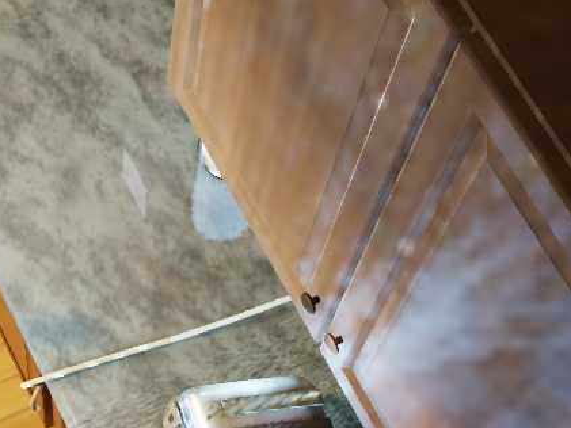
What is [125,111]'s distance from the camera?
2586 mm

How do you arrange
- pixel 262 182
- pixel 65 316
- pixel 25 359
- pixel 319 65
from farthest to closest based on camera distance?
1. pixel 25 359
2. pixel 65 316
3. pixel 262 182
4. pixel 319 65

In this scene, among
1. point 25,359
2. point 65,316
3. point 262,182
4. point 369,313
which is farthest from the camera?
point 25,359

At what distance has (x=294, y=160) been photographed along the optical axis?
165.9cm

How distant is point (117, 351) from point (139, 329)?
0.054 meters

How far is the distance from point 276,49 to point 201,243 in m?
0.967

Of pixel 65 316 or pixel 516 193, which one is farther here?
pixel 65 316

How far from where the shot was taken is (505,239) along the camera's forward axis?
1240mm

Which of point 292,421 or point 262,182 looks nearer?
point 262,182

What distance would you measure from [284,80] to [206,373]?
0.924 m

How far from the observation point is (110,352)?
238.6cm

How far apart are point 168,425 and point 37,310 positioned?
329 mm

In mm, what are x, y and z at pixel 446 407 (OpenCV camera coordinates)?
(178, 213, 1534)

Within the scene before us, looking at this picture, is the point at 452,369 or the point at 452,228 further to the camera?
the point at 452,369

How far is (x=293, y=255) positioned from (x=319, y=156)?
0.262 m

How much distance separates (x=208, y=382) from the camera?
2386 millimetres

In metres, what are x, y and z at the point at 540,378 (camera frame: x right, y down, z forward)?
(0.236, 0.153, 1.290)

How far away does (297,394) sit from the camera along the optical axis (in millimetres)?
2208

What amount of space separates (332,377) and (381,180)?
1031 millimetres

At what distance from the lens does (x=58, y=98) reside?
8.466ft

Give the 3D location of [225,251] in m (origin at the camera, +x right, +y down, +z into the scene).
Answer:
(-0.107, 0.067, 2.493)

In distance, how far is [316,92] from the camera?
1.509 meters

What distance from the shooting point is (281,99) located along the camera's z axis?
63.68 inches
